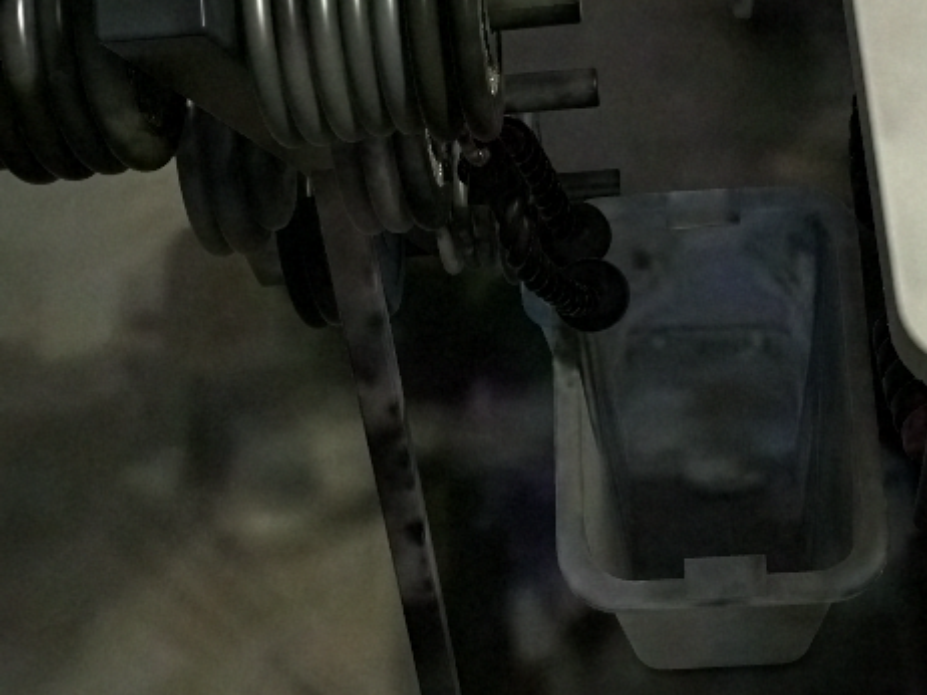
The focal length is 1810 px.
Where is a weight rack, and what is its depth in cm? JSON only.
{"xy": [165, 3], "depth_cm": 80.0}
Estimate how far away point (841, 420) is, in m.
1.531
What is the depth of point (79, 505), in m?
1.892
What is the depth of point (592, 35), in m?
2.124
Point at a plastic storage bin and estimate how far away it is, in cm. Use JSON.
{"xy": [727, 507], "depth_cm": 186.1}
